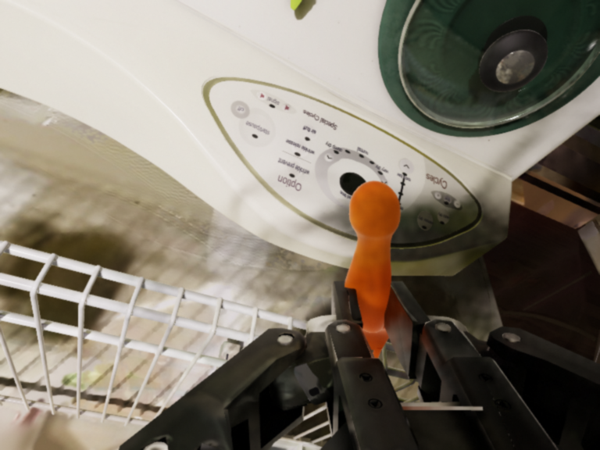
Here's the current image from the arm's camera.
The 3D distance between the spot at pixel x=522, y=331 and the start button at x=256, y=124 comes to thirty-two centimetres.
The start button at x=256, y=124 appears at a camera distance of thirty-nine centimetres.
The spot at pixel x=522, y=331 appears at a camera distance of twelve centimetres.
Between the spot at pixel x=195, y=162 and the spot at pixel x=53, y=381, the one lying at greater depth is the spot at pixel x=53, y=381.
From the lens, the spot at pixel x=512, y=155 is about fifty centimetres away.
From the viewpoint of this photo, the spot at pixel x=25, y=209 is fifty-seven centimetres away.
The real-world distance between the spot at pixel x=512, y=155 and the spot at pixel x=53, y=381 is approximately sixty-three centimetres.
